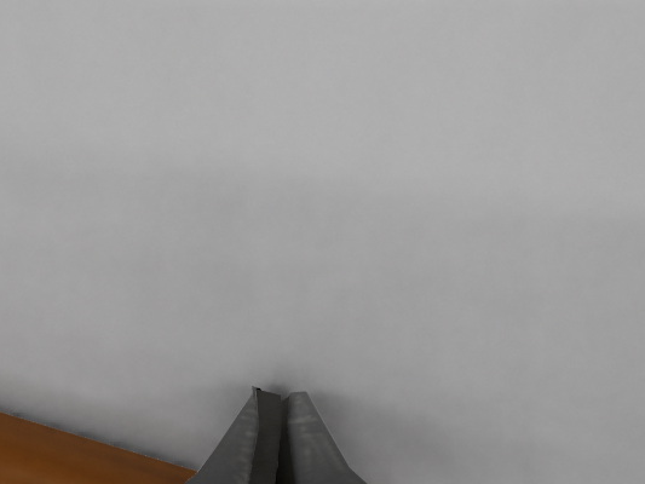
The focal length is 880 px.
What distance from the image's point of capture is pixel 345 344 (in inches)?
5.87

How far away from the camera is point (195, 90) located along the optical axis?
0.478 ft

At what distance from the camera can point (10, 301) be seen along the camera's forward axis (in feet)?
0.488

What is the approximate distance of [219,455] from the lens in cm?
11.0

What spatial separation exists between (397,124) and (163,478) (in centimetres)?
7.0

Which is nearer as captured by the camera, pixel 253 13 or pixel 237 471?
pixel 237 471

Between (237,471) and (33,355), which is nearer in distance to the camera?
(237,471)

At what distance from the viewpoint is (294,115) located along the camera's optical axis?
0.479 feet

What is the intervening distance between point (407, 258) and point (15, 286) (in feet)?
0.217

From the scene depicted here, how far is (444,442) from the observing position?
151mm

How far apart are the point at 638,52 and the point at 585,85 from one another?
10 mm

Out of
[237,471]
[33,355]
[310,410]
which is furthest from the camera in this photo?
[33,355]

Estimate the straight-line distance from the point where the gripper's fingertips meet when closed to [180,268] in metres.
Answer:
0.026

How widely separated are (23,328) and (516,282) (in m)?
0.084

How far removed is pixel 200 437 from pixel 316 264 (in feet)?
0.117

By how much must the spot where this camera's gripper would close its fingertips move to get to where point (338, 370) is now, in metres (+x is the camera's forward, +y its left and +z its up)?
(0.010, -0.010, 0.001)

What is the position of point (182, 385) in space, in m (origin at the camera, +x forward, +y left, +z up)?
(0.150, 0.024, -0.024)

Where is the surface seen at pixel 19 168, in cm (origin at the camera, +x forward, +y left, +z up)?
(14.7, 5.0, 1.2)

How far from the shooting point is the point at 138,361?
0.491 ft

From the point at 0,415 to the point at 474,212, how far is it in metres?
0.086

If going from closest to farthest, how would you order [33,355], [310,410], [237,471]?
[237,471]
[310,410]
[33,355]

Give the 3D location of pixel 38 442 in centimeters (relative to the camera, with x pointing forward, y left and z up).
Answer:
(14.3, 4.6, -3.2)

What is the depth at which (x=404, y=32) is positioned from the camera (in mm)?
145

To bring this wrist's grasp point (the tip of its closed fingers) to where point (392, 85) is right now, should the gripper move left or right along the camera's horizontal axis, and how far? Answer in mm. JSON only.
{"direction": "right", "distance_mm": 19}

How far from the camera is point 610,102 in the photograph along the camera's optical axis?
14.6cm
